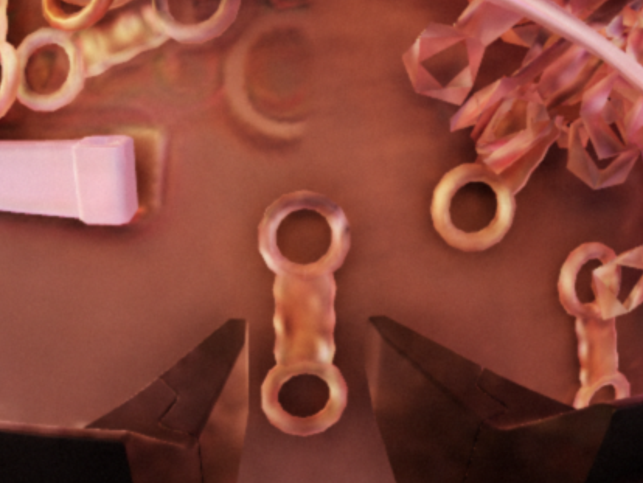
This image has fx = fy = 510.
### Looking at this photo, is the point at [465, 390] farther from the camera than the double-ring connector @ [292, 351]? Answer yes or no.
no

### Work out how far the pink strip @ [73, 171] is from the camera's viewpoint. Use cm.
9.7cm

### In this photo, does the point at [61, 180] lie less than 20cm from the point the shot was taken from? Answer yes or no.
yes

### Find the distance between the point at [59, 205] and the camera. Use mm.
101mm

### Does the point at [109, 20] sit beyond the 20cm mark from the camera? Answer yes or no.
no

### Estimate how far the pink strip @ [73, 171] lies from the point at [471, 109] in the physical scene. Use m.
0.083m

